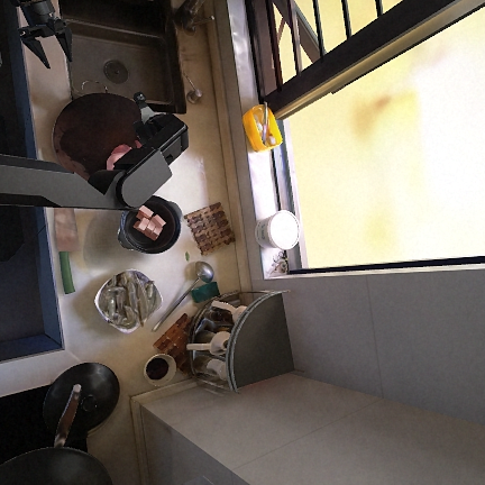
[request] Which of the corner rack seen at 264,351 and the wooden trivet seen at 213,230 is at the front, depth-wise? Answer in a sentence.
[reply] It's the corner rack.
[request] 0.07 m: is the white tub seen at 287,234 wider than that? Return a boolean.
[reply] true
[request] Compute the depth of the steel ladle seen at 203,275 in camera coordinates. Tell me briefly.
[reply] About 1.42 m.
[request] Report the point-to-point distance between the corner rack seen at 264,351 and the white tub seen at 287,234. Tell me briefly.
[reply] Looks like 0.39 m.
